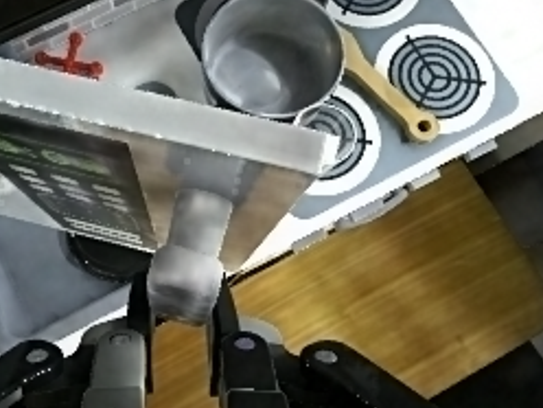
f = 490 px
The grey pot located at (257, 66) from pixel (377, 183), distance?
A. 90 cm
B. 29 cm
C. 16 cm
D. 51 cm
C
Please report the distance between the lens and the wooden utensil located at (379, 84).
A. 112 cm
B. 51 cm
C. 23 cm
B
For this image, determine the depth of the grey pot located at (257, 66).
A. 90 cm
B. 50 cm
C. 28 cm
D. 15 cm
B
does pixel (53, 316) exceed 80 cm in distance from the camera
A. Yes
B. No
B
Find out if pixel (130, 367) is farther than 20 cm from the camera
A. No
B. Yes
A
how far away is pixel (362, 380) from the camera in this shot
A. 11 cm
B. 4 cm
C. 7 cm
A
Distance, the wooden utensil located at (379, 84) to pixel (134, 338)?
A. 44 cm
B. 21 cm
A
